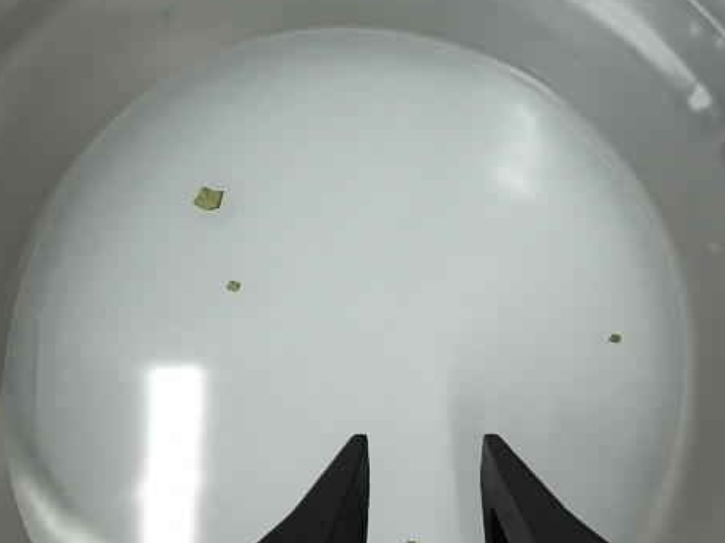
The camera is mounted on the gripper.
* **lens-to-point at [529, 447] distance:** 156 mm
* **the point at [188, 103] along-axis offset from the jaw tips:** 101 mm
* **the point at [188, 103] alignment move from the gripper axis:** 78 mm left, then 61 mm up
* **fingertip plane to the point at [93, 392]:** 44 mm
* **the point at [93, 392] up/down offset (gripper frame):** 16 mm down
